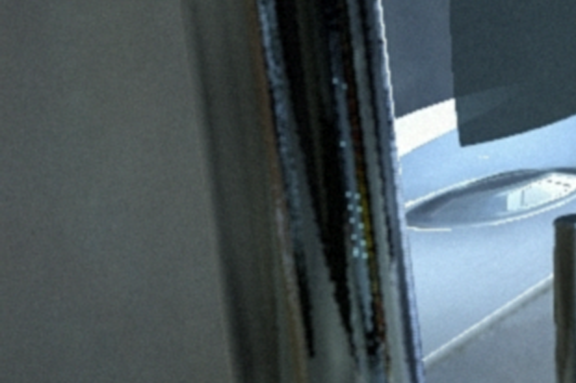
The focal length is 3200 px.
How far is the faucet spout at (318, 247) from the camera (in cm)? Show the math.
Physical size: about 2.7 cm
Opposite edges: (214, 260), (408, 236)
Apparent size = sqrt((408 - 214)^2 + (260 - 236)^2) = 195 px
Distance from the camera = focal length * physical size / apparent size = 3200 * 2.7 / 195 = 44.3 cm
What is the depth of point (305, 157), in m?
0.429
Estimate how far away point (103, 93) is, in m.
0.550
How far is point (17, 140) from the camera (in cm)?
52.6
